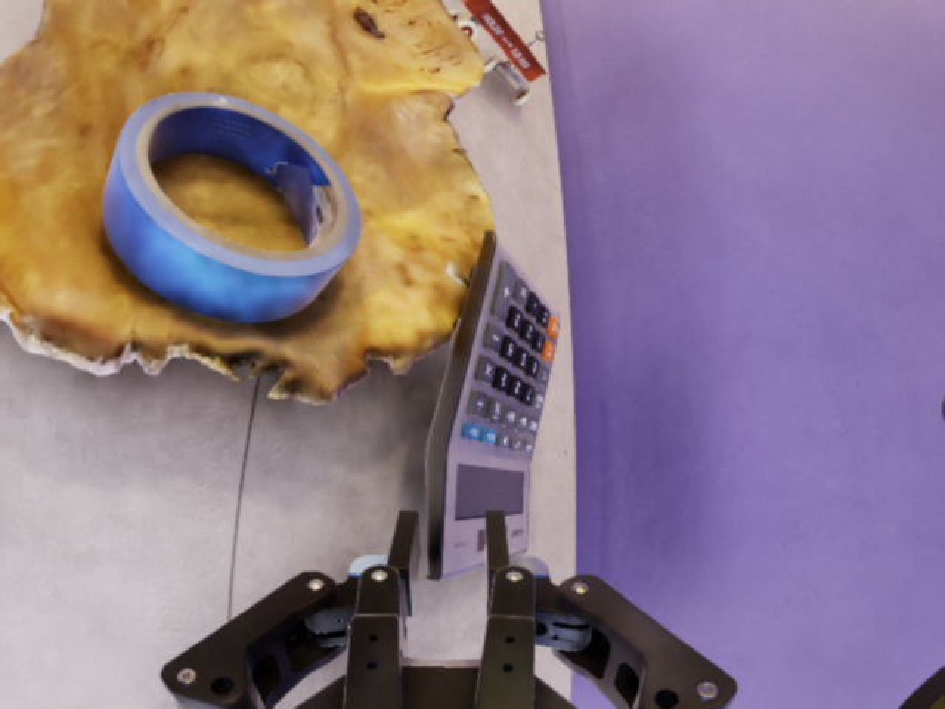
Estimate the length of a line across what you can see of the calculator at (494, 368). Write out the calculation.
True span ≈ 13.9 cm
Opposite edges: (465, 571), (512, 254)
Span in pixels = √((512 − 465)² + (571 − 254)²) = 320 px
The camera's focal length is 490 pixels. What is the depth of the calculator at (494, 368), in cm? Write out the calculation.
Distance = focal length × true span ÷ span in pixels = 490 × 13.9 ÷ 320 = 21.3 cm
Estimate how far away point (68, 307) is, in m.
0.097
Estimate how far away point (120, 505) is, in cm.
12.9
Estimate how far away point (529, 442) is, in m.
0.256
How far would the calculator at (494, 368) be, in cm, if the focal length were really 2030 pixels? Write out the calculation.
Distance = focal length × true span ÷ span in pixels = 2030 × 13.9 ÷ 320 = 88.2 cm
